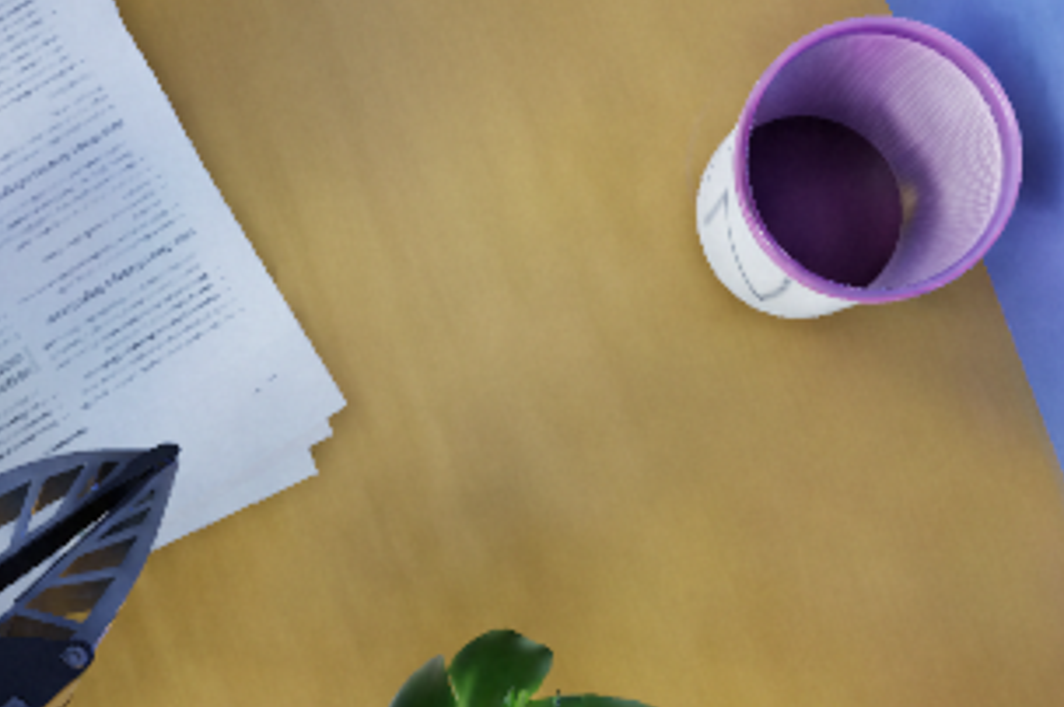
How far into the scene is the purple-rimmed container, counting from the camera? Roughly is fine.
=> 19in.
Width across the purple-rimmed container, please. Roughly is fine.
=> 4in.
